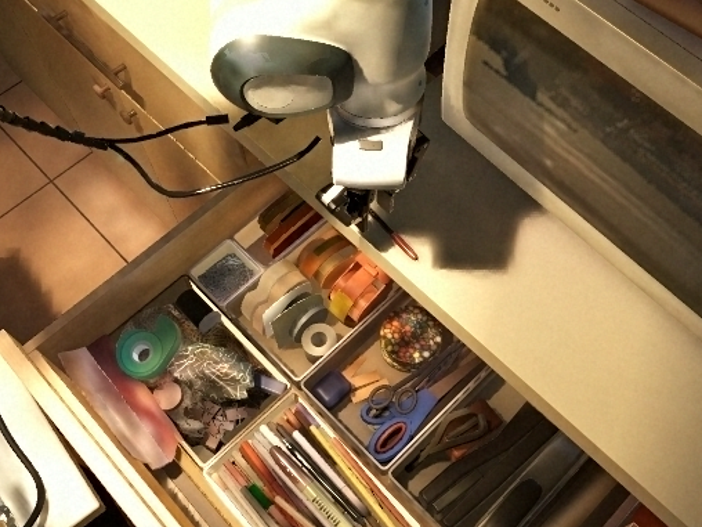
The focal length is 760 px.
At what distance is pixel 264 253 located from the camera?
109.6cm

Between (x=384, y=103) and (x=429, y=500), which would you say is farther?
(x=429, y=500)

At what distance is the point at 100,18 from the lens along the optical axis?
3.681 feet

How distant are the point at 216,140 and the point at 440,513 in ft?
1.930

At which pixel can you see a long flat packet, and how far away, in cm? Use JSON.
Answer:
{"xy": [152, 425], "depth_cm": 92.4}

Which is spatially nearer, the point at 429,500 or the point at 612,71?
the point at 612,71

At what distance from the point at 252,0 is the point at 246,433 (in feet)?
1.769

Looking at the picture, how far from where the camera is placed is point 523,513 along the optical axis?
0.847 meters

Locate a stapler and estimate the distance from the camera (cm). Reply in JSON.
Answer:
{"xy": [529, 493], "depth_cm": 85.8}

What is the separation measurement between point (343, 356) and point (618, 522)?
0.383 metres

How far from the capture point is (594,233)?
2.619 feet

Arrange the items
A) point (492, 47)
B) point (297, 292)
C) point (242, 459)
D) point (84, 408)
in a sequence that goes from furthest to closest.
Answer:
point (297, 292) > point (242, 459) > point (84, 408) > point (492, 47)

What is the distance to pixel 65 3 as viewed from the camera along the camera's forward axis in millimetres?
1216

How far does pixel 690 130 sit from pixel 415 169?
294 mm

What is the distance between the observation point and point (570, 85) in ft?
2.228

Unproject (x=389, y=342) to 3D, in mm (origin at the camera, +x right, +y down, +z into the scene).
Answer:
(49, 102, 983)

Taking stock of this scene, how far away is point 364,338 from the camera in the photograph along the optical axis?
1015 millimetres

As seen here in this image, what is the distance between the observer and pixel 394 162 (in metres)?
0.650

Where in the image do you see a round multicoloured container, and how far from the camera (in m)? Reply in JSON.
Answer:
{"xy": [405, 335], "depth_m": 0.987}

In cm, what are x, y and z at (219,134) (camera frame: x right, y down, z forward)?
(-18.3, -17.9, 105.4)
